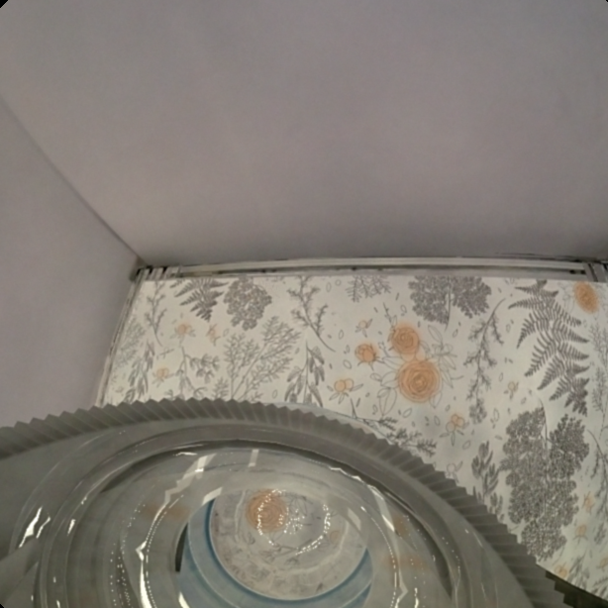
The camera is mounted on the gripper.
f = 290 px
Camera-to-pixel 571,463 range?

About 164 mm

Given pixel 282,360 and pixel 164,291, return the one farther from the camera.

Pixel 164,291

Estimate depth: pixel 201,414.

About 18 mm

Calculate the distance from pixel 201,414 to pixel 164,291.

About 386 mm

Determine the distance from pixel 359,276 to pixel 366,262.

About 36 mm

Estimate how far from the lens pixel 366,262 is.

About 335 mm

